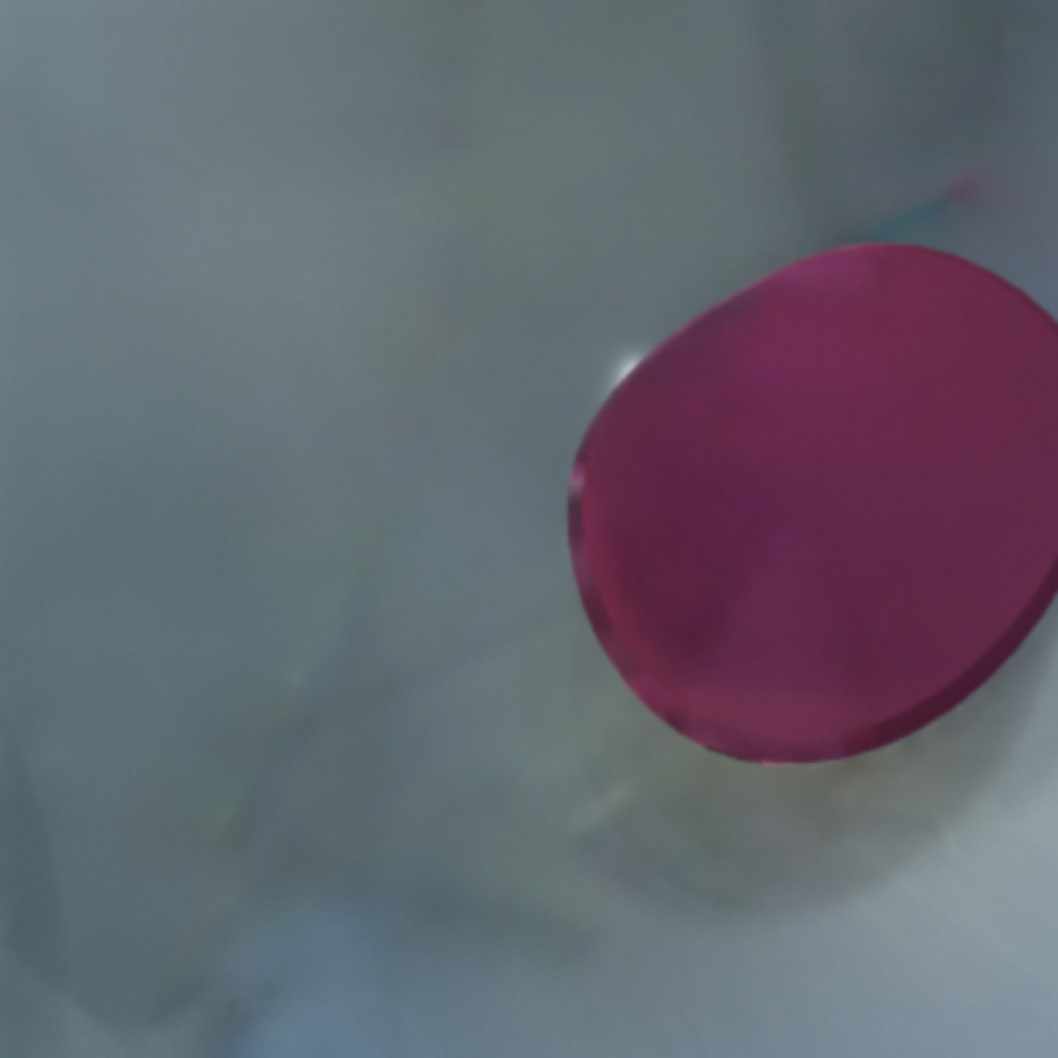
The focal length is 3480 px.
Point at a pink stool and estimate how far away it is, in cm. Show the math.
Position in the image: (903, 508)
Edges: (623, 679), (1054, 320)
Span in the image = √((1054 − 623)² + (679 − 320)²) = 561 px
Actual span ≈ 23.8 cm
Depth = focal length × actual span ÷ span in the image = 3480 × 23.8 ÷ 561 = 147.6 cm
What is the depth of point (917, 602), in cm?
137.2
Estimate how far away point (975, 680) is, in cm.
136.6
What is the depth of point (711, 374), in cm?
140.7
